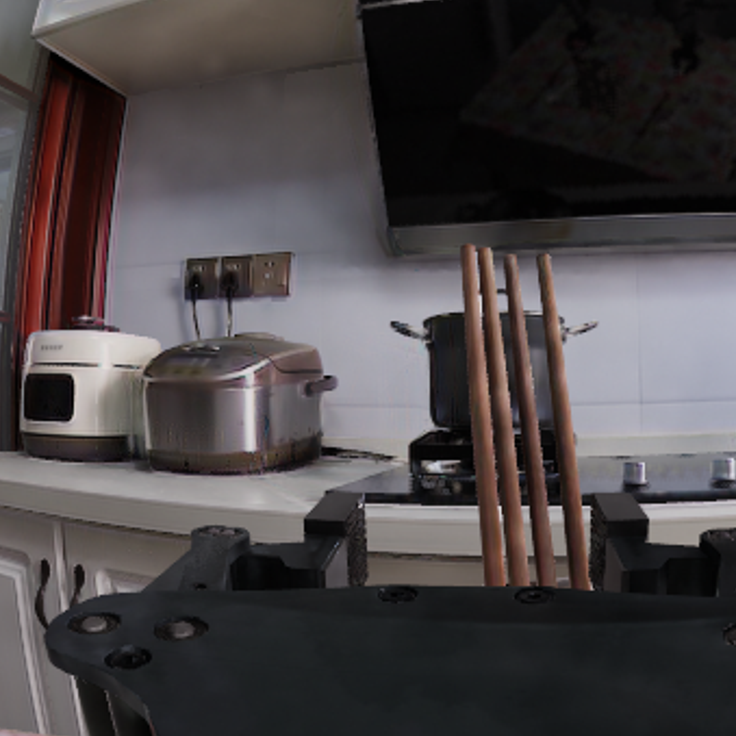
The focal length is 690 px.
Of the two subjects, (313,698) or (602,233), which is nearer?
(313,698)

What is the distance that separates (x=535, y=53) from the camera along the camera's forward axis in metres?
1.019

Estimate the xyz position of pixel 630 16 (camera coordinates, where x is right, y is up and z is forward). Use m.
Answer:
(0.403, 0.559, 0.942)

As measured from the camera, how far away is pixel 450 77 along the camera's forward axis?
1.080 meters

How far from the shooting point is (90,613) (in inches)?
2.89

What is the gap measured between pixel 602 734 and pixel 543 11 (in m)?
1.137

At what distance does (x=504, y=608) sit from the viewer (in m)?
0.075

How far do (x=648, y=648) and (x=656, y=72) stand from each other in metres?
1.126

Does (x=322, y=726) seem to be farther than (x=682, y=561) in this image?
No

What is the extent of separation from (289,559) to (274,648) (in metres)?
0.042

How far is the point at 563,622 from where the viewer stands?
7.0 cm

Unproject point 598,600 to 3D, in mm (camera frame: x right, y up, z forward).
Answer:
(26, -27, 74)

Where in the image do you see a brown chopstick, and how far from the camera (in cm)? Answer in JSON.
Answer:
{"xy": [572, 535], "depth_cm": 22.2}

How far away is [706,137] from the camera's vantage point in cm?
99.7

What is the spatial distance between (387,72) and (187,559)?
44.80 inches

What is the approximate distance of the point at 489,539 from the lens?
8.55 inches

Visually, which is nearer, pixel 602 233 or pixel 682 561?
pixel 682 561

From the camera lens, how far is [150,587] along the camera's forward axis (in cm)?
8.9
